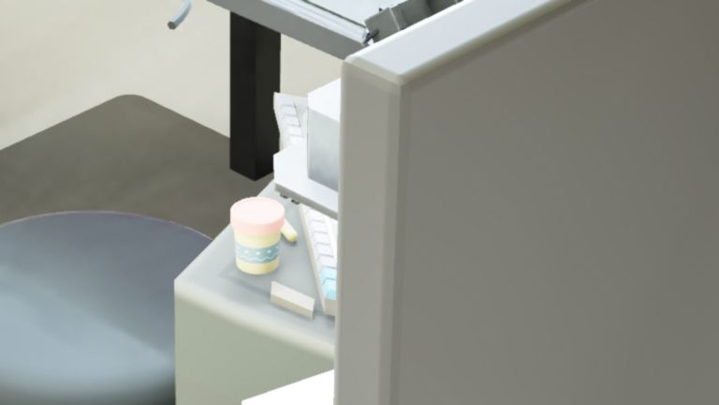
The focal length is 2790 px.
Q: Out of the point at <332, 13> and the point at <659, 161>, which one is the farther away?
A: The point at <332, 13>.
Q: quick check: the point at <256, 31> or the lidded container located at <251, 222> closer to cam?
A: The lidded container located at <251, 222>.
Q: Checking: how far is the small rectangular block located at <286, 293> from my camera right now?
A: 2.31 metres.
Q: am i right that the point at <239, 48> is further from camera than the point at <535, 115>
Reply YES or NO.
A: YES.
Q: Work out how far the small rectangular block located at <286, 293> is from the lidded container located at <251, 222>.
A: 0.07 metres.
